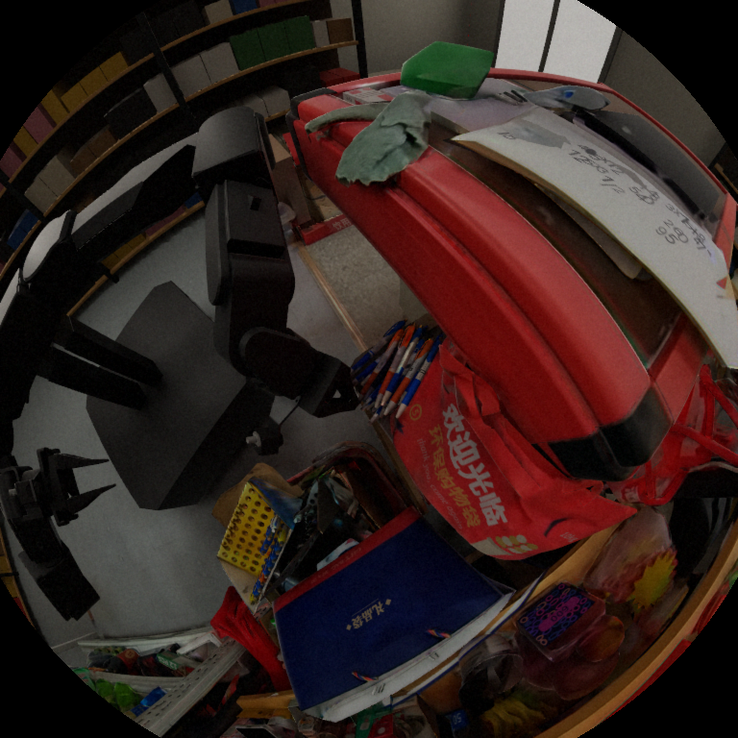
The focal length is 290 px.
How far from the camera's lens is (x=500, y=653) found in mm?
234

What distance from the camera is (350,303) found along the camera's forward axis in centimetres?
105.4

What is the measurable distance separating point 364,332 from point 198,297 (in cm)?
76.7

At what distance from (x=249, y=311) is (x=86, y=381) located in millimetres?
661

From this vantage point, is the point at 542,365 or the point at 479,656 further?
the point at 479,656

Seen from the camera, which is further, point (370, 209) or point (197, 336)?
point (197, 336)

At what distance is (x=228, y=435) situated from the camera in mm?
774

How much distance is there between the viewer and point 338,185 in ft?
0.97

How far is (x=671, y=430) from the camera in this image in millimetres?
290

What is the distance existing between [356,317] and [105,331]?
1.40 m

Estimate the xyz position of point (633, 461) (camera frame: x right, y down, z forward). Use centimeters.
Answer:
(16.4, 5.8, 12.2)

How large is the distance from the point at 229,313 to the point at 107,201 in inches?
12.73

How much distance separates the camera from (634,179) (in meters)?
0.17

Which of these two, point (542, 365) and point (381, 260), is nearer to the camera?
point (542, 365)

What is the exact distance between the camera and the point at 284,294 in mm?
258

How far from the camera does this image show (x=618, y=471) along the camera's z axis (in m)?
0.14

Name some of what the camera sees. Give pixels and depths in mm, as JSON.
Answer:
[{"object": "grey green cloth", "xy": [396, 145], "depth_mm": 188}, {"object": "red bag", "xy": [520, 521], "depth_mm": 222}, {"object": "blue paper bag", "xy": [339, 649], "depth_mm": 242}]

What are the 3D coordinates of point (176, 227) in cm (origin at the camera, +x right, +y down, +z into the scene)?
(-111.3, -81.9, 129.1)
